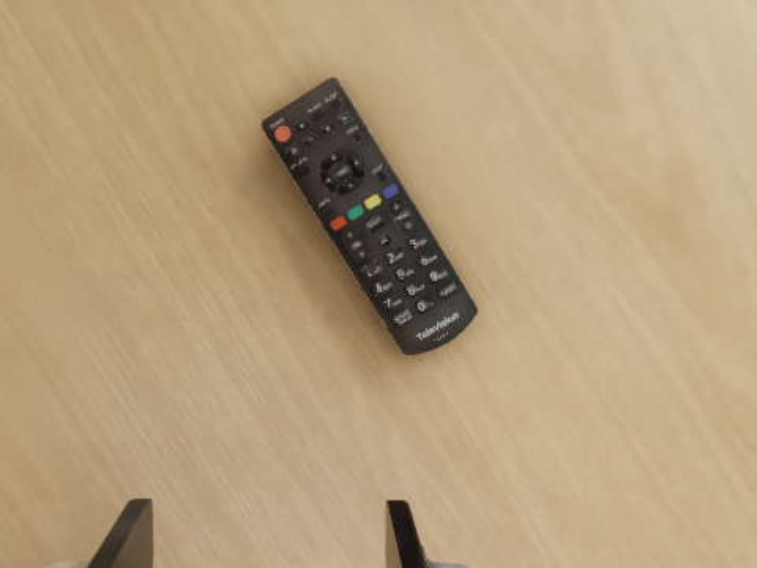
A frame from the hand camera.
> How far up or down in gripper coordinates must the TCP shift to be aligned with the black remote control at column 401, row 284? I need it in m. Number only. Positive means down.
-0.051
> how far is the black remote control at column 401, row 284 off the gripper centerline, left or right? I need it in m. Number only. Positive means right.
+0.061
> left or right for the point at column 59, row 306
left
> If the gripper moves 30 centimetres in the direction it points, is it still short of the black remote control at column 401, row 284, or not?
nope
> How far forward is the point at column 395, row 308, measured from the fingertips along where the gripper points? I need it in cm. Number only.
15.9
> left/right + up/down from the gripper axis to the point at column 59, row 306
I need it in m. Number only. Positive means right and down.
(-0.139, -0.036)
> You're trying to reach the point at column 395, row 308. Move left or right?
right
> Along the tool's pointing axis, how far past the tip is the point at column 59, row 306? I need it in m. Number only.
0.181
